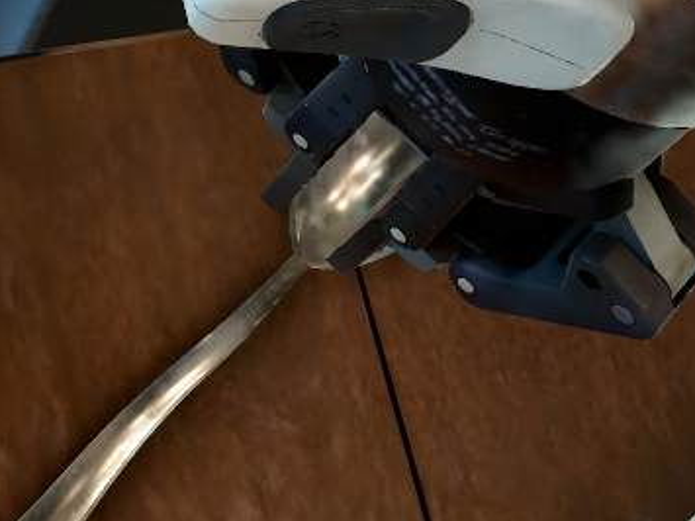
The point at <65, 42> is further than the point at <365, 363> by how much? Use a full sentence. Relative to the camera, the point at <65, 42> is deeper than the point at <365, 363> by 14.8 inches.
i need the depth for the point at <574, 392>
Use a full sentence. The point at <574, 392> lies at roughly 28.1 inches from the camera.
Give me the range from the camera to the point at <241, 480>. Tell me briefly. The depth at the point at <241, 480> is 26.5 inches.
How far does the camera sit from the point at <412, 478>? Use a full sentence. Looking through the camera, the point at <412, 478> is about 27.1 inches away.
Along the viewing direction, how far away is the point at <492, 467>? Use a full sentence. From the viewpoint of this photo, the point at <492, 467> is 27.5 inches away.
Less than 11 inches from the camera: is that where the point at <47, 210> is? no
In the actual world, the point at <412, 478> is how far from the point at <574, 392>? Use a full sentence. As the crow flies, the point at <412, 478> to the point at <574, 392> is 2.3 inches.
